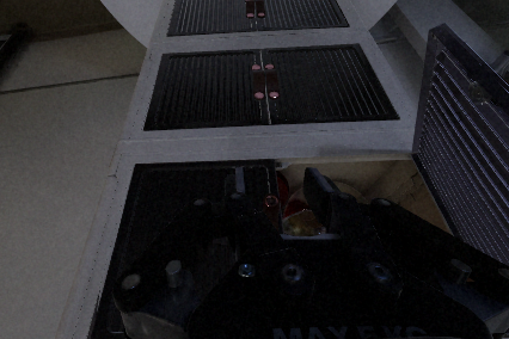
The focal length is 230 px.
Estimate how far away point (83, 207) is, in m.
0.719
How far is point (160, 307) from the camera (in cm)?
7.2
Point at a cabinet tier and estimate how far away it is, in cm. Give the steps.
Location: (341, 87)
Edges: (134, 90), (397, 77)
Span in the image = √((397 - 134)² + (90 - 77)²) = 263 px
True span ≈ 45.9 cm
Distance from the camera = focal length · true span / span in the image = 230 · 45.9 / 263 = 40.1 cm
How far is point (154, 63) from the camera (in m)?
0.446
